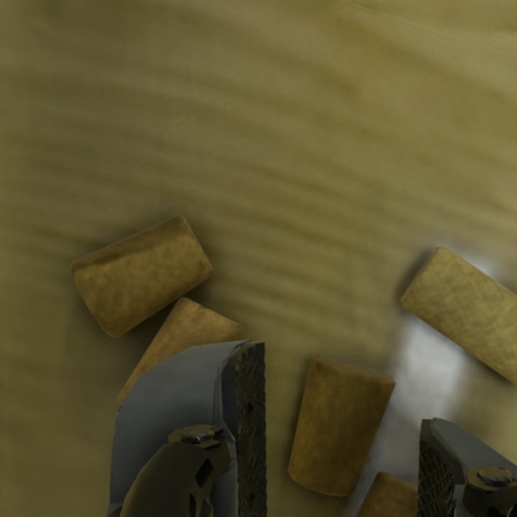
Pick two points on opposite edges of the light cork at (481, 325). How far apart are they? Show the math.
Actual span ≈ 1.9 cm
Opposite edges: (465, 350), (507, 288)
Span in the image = √((507 - 465)² + (350 - 288)²) = 75 px
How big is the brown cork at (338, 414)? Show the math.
Actual span ≈ 3.3 cm
Opposite edges: (313, 490), (356, 363)
Span in the image = √((356 - 313)² + (490 - 363)²) = 134 px
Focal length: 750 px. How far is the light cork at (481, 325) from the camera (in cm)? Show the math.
Depth = focal length × actual span / span in the image = 750 × 1.9 / 75 = 19.0 cm
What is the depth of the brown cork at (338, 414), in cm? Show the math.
Depth = focal length × actual span / span in the image = 750 × 3.3 / 134 = 18.5 cm
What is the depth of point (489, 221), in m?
0.206
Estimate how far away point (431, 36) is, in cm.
21.0
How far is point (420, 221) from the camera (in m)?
0.206
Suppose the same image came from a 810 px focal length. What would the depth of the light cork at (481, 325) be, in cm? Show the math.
Depth = focal length × actual span / span in the image = 810 × 1.9 / 75 = 20.5 cm
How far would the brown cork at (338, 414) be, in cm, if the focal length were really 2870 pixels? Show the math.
Depth = focal length × actual span / span in the image = 2870 × 3.3 / 134 = 70.7 cm
